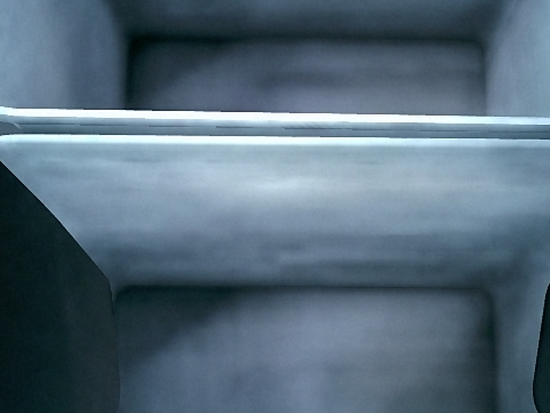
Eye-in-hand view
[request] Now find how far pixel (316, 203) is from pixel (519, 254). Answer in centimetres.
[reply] 4.9 centimetres.
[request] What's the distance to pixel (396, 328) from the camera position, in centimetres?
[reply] 18.9 centimetres.
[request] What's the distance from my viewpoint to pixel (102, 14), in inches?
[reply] 7.0 inches.
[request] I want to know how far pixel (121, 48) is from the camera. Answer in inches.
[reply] 7.7 inches.
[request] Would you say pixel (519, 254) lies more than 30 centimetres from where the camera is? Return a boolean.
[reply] False
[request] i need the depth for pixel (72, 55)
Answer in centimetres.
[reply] 15.6 centimetres.
